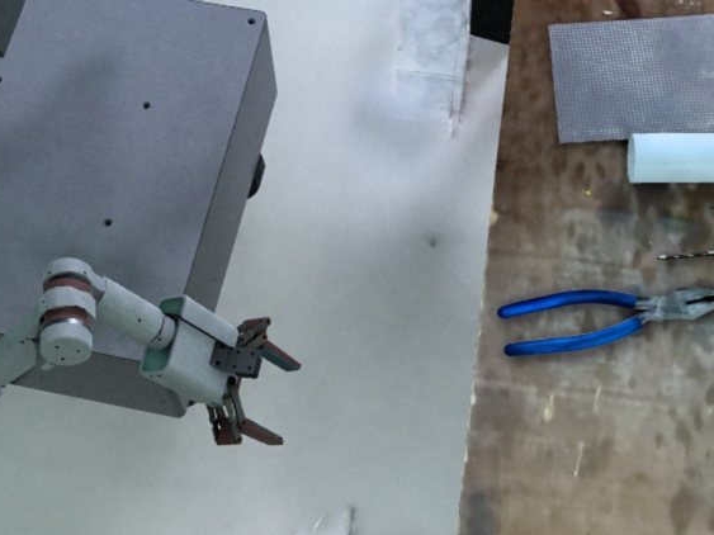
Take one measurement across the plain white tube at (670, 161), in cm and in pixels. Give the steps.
Actual size ≈ 4.7 cm
Endpoints: (670, 133), (670, 182)
Size in the image = 182 - 133 = 49 px
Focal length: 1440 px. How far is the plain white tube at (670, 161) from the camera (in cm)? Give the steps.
Depth = focal length · actual size / size in the image = 1440 · 4.7 / 49 = 138.1 cm
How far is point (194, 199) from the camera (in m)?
1.921
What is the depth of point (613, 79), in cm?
145.6
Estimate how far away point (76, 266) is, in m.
1.329
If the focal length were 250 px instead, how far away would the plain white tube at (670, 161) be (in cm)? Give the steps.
Depth = focal length · actual size / size in the image = 250 · 4.7 / 49 = 24.0 cm
